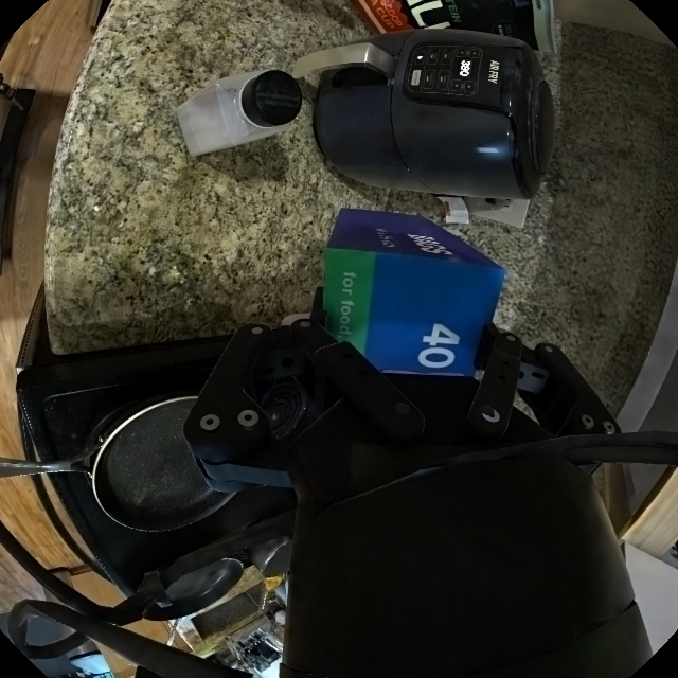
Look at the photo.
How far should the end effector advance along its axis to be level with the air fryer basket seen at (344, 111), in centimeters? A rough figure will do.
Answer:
30 centimeters ahead.
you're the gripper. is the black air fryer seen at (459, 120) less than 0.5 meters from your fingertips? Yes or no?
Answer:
Yes.
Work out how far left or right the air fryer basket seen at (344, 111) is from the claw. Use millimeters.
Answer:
About 35 millimeters to the left, I think.
